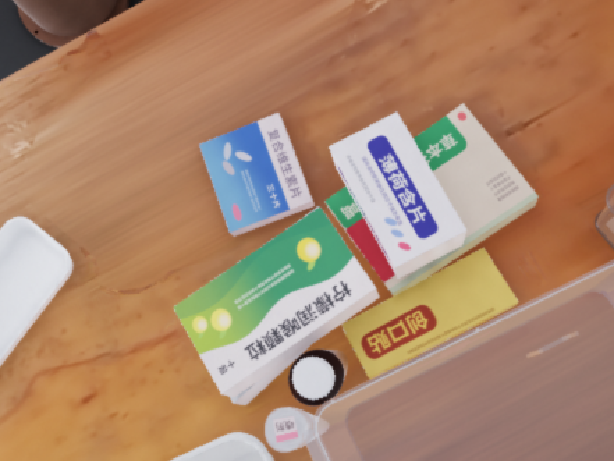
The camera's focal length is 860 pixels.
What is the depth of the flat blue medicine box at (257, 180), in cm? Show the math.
Physical size ≈ 9.0 cm
Endpoints: (238, 129), (273, 221)
Size in the image = √((273 − 238)² + (221 − 129)²) = 98 px
Depth = focal length × physical size / size in the image = 860 × 9.0 / 98 = 79.0 cm
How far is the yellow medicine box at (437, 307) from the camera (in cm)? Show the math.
Physical size ≈ 13.5 cm
Endpoints: (354, 350), (501, 275)
Size in the image = √((501 − 354)² + (350 − 275)²) = 165 px
Depth = focal length × physical size / size in the image = 860 × 13.5 / 165 = 70.4 cm
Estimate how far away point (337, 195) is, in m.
0.733
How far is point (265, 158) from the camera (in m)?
0.768
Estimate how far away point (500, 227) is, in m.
0.734
